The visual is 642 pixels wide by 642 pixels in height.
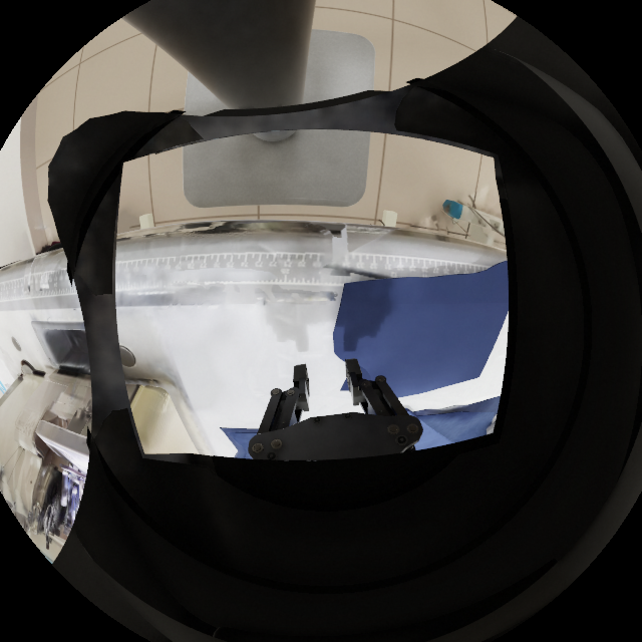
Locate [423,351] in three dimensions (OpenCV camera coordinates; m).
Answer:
(0.088, 0.026, 0.200)

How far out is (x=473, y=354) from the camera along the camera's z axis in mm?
214

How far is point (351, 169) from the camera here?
0.533m

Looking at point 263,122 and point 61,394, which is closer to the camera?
point 263,122

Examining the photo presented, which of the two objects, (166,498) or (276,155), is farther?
(276,155)

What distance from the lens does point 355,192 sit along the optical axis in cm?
56.5

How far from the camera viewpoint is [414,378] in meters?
0.218

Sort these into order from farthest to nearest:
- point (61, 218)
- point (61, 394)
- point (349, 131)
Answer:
1. point (349, 131)
2. point (61, 394)
3. point (61, 218)

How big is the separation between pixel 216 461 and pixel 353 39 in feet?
2.565

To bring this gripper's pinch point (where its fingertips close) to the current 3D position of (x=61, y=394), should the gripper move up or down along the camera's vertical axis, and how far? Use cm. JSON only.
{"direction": "down", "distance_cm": 4.5}

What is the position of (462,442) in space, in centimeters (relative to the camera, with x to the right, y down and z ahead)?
(1.3, 1.2, 1.9)

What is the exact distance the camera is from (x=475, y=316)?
188 millimetres

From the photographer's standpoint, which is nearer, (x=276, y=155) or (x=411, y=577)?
(x=411, y=577)

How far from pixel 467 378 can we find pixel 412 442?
171 millimetres

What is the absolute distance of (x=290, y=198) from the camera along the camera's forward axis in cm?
56.1

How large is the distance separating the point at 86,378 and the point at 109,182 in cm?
31.0

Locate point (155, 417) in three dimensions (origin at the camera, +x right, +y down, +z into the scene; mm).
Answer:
(-129, 76, 157)

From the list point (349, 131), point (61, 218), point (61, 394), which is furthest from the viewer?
point (349, 131)

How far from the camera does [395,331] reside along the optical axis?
0.187 meters

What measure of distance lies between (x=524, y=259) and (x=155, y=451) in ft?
0.713

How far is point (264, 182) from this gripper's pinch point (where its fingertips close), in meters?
0.530

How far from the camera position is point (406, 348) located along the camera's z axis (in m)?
0.197

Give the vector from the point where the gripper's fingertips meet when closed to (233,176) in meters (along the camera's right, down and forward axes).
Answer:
(-0.218, -0.387, 0.332)

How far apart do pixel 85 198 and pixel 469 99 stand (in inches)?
0.96

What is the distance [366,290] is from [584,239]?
0.161 m

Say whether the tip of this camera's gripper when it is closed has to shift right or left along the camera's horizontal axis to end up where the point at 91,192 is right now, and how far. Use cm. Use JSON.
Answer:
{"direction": "left", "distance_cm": 1.8}

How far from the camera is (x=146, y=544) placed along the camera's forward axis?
0.009 meters
